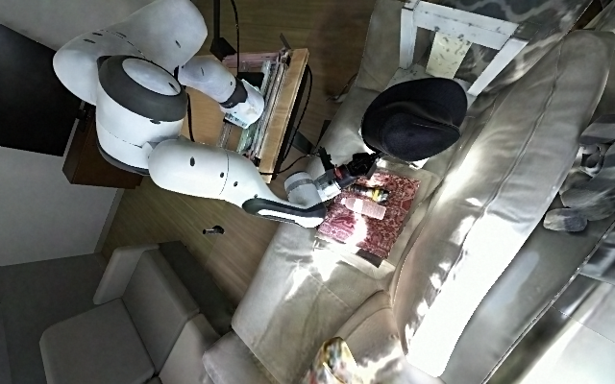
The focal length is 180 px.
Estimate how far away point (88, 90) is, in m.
0.291
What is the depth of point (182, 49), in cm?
43.6
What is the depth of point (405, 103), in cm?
44.5
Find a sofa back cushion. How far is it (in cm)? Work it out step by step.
Position in the image: (493, 183)
Edges: (405, 356), (581, 29)
Apparent size = √((581 - 405)² + (356 - 29)²) = 371 px
Actual size ≈ 92.8 cm
Depth = focal length · actual size / apparent size = 180 · 92.8 / 371 = 45.0 cm
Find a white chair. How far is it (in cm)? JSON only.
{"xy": [456, 29], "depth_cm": 39.3}
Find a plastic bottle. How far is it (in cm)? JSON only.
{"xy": [364, 206], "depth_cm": 79.9}
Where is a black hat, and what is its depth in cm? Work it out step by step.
Position in the image: (433, 111)
Edges: (407, 80), (422, 159)
Apparent size = √((422 - 407)² + (159 - 80)²) = 80 px
Actual size ≈ 20.2 cm
Depth = focal length · actual size / apparent size = 180 · 20.2 / 80 = 45.5 cm
